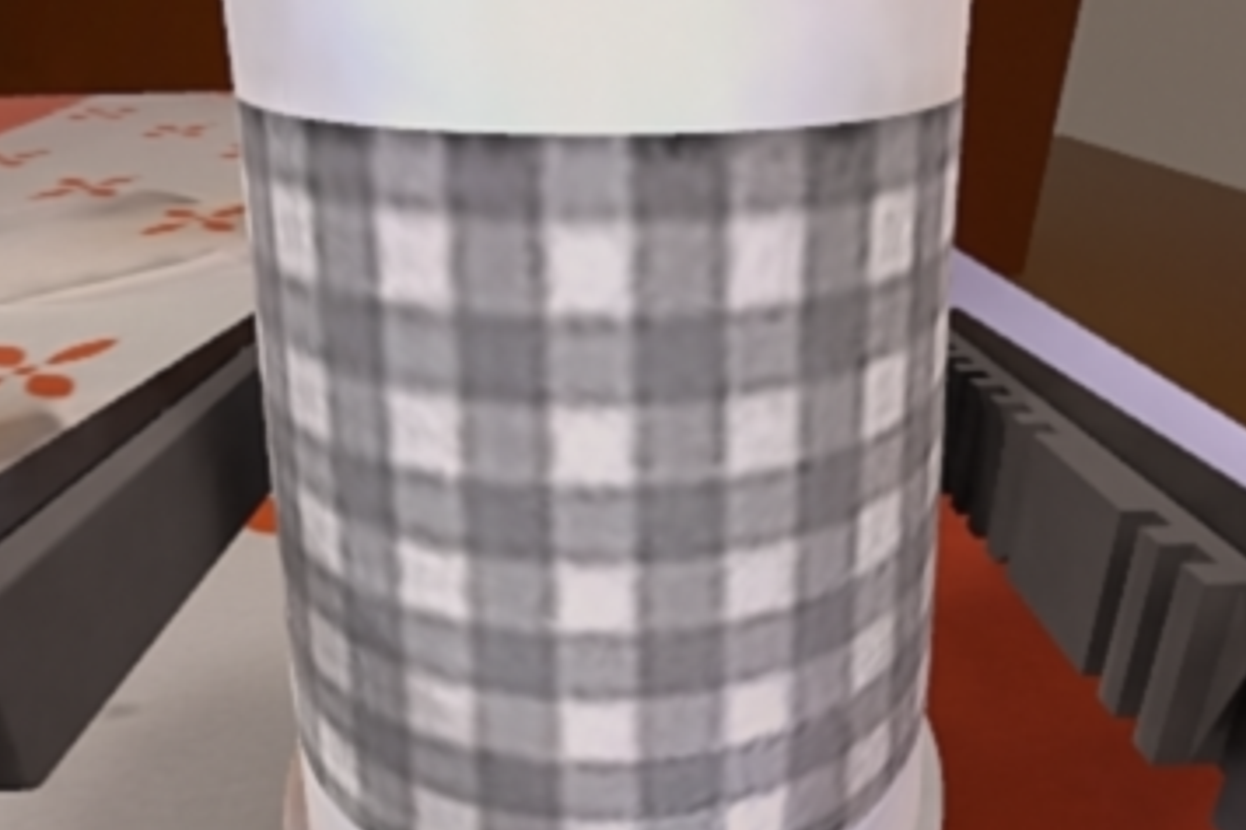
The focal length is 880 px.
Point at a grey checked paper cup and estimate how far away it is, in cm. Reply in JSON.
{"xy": [481, 148], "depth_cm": 4.8}
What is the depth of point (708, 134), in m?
0.048
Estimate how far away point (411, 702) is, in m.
0.066
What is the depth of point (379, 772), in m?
0.071
